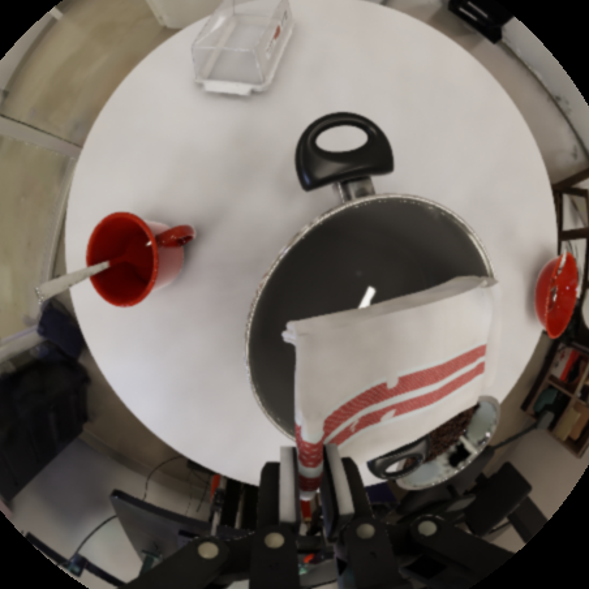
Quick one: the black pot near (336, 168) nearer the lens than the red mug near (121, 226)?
yes
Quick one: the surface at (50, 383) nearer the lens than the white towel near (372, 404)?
no
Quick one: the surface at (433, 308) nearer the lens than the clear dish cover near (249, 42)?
yes
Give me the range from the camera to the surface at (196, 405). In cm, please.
31.3 centimetres
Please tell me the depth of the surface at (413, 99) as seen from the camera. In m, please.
0.242 metres
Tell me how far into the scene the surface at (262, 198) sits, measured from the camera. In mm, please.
262 millimetres
